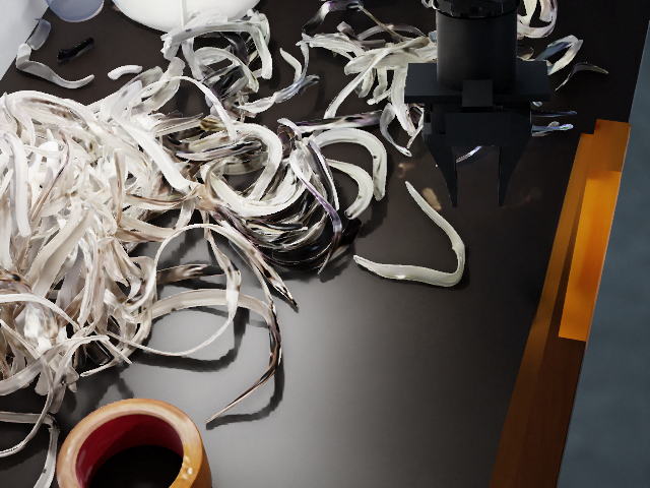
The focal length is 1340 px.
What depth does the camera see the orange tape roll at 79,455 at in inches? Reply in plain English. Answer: From the lens, the orange tape roll at 79,455 is about 36.7 in away.
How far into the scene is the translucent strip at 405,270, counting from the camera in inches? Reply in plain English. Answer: The translucent strip at 405,270 appears at a camera distance of 41.4 in.
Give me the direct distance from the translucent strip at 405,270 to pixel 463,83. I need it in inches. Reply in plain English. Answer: Straight-line distance, the translucent strip at 405,270 to pixel 463,83: 7.4 in.
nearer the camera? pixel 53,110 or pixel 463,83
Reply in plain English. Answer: Between pixel 53,110 and pixel 463,83, the one that comes first in depth is pixel 463,83.
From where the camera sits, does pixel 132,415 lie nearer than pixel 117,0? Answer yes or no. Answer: yes
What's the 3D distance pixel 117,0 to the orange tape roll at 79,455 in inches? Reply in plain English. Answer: The distance separating pixel 117,0 and the orange tape roll at 79,455 is roughly 20.7 in.
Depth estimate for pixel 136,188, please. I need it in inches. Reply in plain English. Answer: The z-distance from the camera to pixel 136,188 is 42.9 in.
